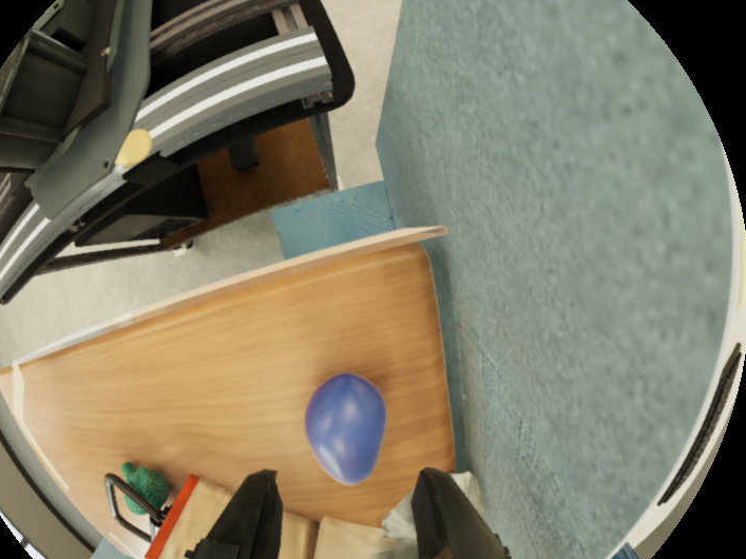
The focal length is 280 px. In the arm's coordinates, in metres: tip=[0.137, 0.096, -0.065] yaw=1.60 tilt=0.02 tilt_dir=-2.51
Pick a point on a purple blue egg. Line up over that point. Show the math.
Purple blue egg: pixel (352, 448)
Spot straight below the gripper: (348, 452)
Offset right in the image ≈ 0.002 m
Offset up in the image ≈ 0.002 m
Image right, in the arm's axes = (cos(yaw), sin(yaw)) = (cos(1.60), sin(1.60)) = (-0.029, 1.000)
Image up, in the arm's axes = (-sin(yaw), cos(yaw)) = (-1.000, -0.029)
Move = offset right · image right + offset up · image up = 0.002 · (-0.029, 1.000) + 0.002 · (-1.000, -0.029) = (-0.002, 0.002) m
Goal = tip + move = (0.137, 0.096) + (-0.002, 0.002) = (0.135, 0.098) m
Length of the move = √((-0.002)² + 0.002²) = 0.003 m
Already lined up (within 0.02 m)? 0.003 < 0.02, so yes
